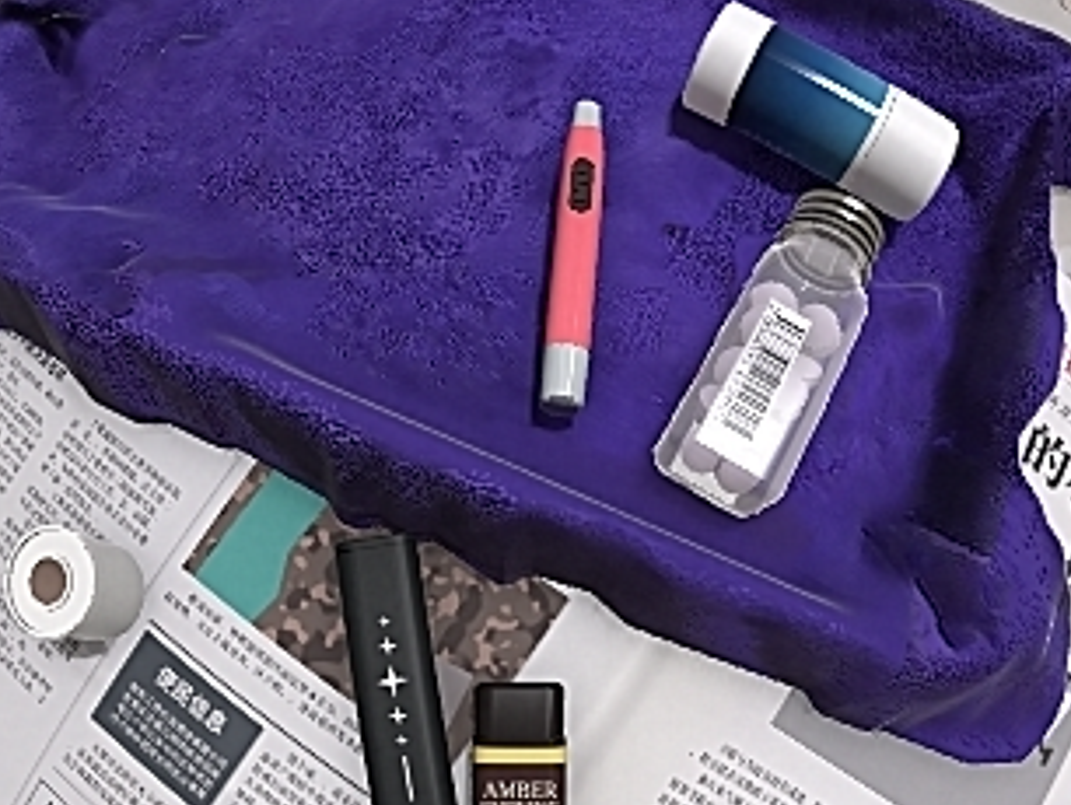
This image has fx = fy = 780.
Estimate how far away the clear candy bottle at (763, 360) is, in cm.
18.3
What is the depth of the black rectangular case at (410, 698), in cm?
18.6
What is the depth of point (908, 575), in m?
0.170
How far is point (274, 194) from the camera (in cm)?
21.3
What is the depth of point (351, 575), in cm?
18.7
